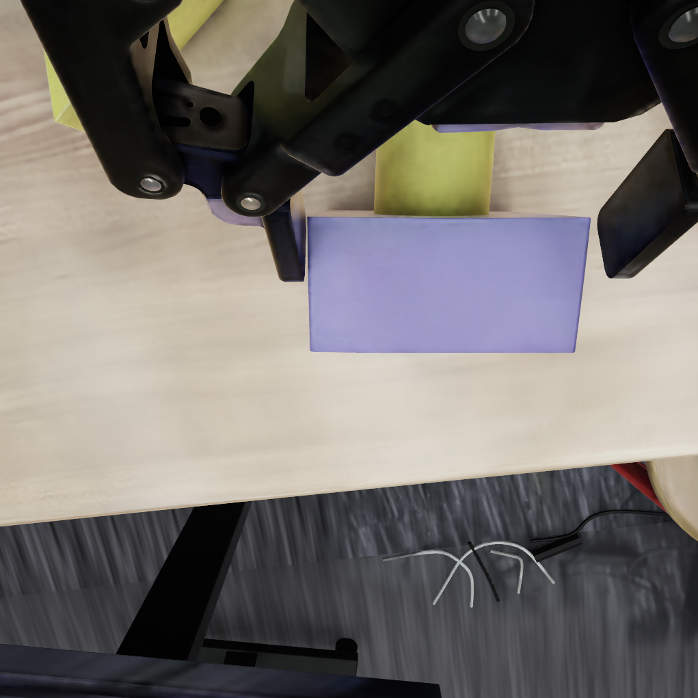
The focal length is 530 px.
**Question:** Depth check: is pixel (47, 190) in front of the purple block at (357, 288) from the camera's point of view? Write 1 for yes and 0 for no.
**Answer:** 0

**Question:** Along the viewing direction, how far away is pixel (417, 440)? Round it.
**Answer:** 24 cm

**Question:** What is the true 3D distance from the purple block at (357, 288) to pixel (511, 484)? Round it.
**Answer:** 131 cm

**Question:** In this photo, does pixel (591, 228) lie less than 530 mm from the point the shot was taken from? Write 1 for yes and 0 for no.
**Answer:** 1

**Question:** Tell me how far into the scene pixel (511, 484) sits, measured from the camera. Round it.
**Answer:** 134 cm

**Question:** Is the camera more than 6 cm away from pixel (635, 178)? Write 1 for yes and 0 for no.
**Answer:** 1

